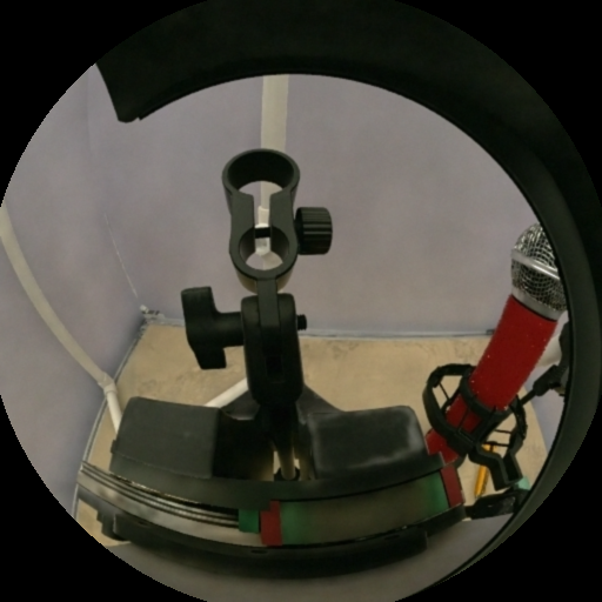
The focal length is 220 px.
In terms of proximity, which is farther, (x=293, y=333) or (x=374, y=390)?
(x=374, y=390)

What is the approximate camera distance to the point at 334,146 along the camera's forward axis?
0.281 meters

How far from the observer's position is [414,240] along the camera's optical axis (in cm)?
38.0

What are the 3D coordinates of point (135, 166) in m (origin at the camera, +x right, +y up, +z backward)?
(-0.327, 0.267, -0.282)

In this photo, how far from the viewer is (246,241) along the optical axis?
6.7 cm

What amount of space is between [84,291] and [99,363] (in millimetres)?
183

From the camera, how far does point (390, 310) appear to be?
0.506 m

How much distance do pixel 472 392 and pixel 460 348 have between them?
0.518 m

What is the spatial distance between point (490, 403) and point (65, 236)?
647 mm

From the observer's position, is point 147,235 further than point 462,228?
Yes

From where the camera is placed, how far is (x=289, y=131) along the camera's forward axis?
26.7 cm

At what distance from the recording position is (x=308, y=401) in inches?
3.21

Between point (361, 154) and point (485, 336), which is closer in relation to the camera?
point (361, 154)

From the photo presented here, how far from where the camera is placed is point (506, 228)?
0.325 meters

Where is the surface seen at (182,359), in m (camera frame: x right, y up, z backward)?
(-0.275, -0.135, -0.441)

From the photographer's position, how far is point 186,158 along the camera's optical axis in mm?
288

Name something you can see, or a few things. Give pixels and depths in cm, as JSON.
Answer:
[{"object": "black stand", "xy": [268, 315], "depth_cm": 5.8}, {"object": "red microphone", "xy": [537, 325], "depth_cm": 6.2}, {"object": "white pipe stand", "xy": [114, 413], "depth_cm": 28.3}]

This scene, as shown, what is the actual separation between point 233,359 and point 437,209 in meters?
0.526
